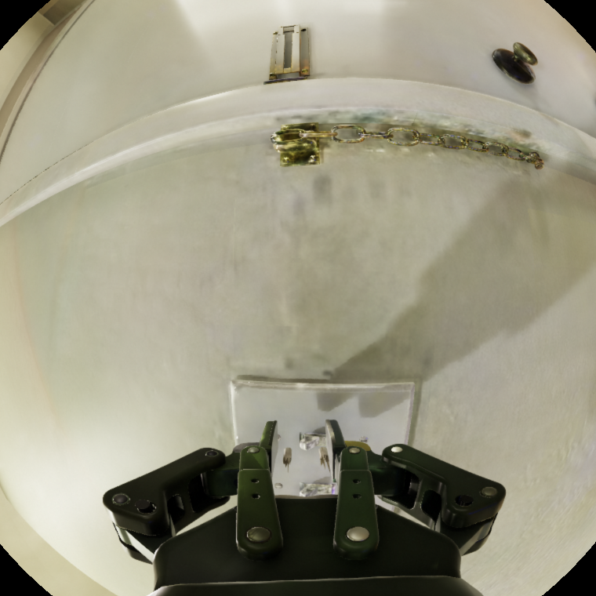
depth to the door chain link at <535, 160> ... 129 mm.
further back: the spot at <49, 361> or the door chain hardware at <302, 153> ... The spot at <49, 361>.
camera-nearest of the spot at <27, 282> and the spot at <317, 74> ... The spot at <317, 74>.
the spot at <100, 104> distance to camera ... 205 mm.
